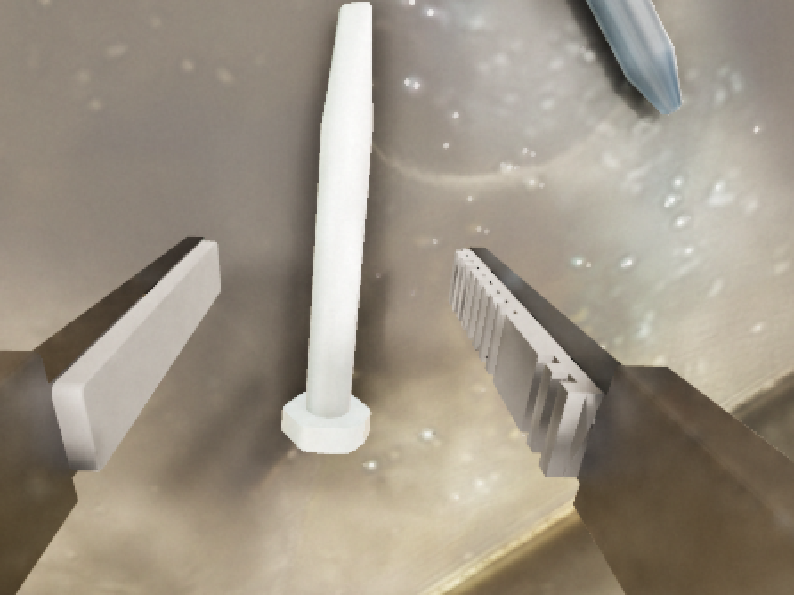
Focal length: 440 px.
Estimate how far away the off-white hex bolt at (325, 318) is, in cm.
15.4
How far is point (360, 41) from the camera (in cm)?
14.4
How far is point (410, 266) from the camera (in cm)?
17.8
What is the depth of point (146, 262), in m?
0.174
